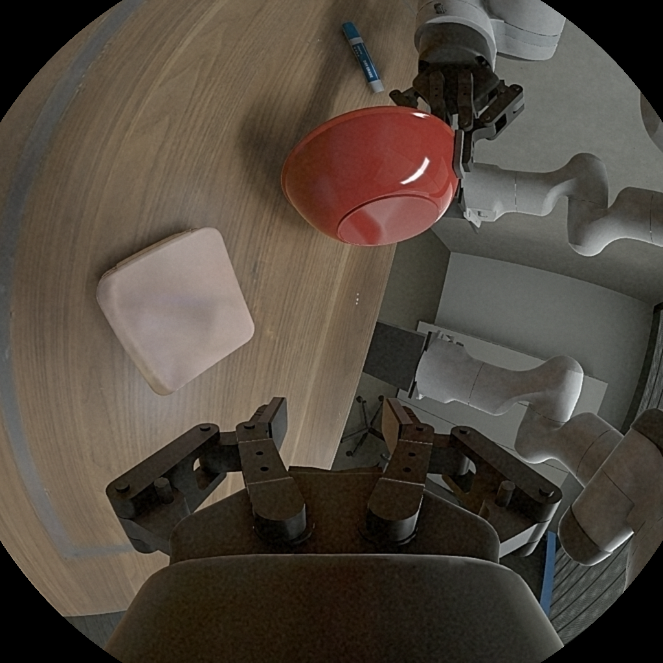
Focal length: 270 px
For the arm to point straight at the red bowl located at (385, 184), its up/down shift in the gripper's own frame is 143 mm up.
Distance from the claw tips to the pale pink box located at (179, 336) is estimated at 118 mm.
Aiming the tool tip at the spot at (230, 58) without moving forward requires 98 mm to the left and 305 mm up.
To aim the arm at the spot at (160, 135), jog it 139 mm to the left and 204 mm up.
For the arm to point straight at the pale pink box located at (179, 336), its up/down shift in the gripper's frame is 42 mm up.
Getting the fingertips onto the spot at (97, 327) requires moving 188 mm to the left, 49 mm up and 14 mm forward.
